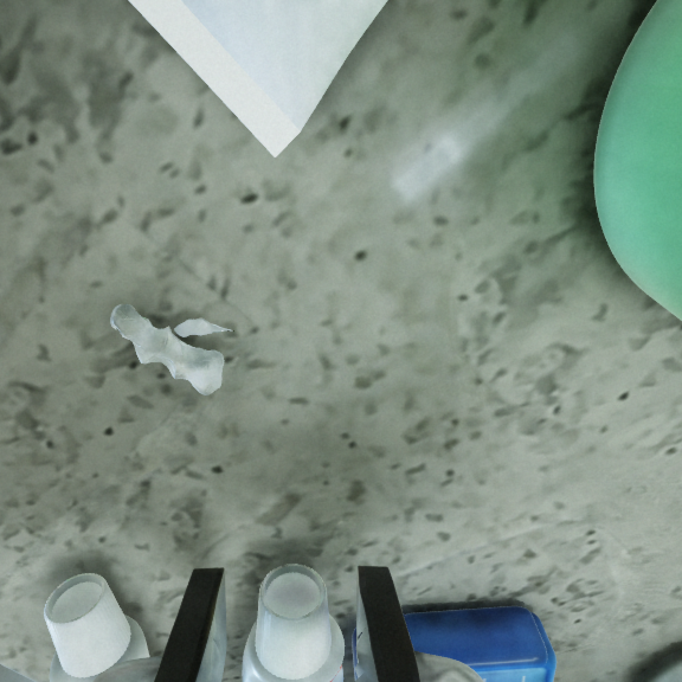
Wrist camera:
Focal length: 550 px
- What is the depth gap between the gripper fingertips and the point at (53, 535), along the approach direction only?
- about 1.4cm
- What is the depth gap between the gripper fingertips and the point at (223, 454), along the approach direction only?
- about 0.5cm
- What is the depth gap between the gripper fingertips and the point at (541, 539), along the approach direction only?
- about 1.5cm
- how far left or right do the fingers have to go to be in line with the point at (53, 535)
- 6.0cm to the left
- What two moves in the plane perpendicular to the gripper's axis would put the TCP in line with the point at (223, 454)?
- 1.6cm to the left, then 3.4cm up
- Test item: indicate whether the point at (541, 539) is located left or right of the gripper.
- right
